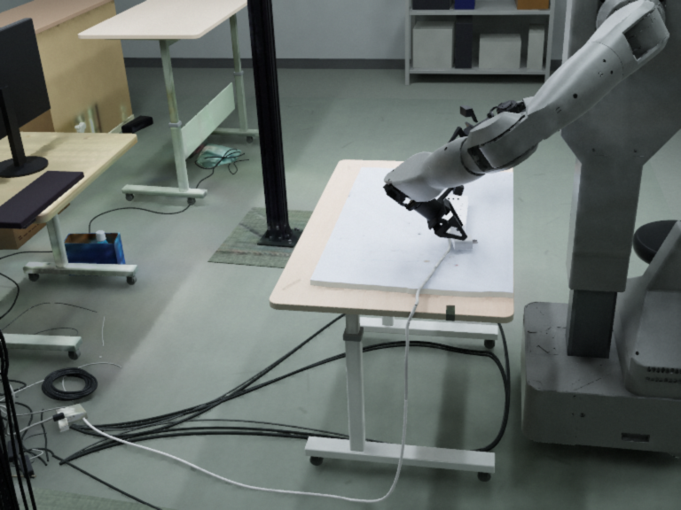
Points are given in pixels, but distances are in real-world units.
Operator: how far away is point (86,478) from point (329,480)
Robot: ~0.73 metres
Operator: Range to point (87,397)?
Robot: Roughly 2.80 metres from the viewpoint.
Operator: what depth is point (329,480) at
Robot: Roughly 2.40 metres.
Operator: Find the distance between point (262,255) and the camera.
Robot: 3.69 metres from the camera.
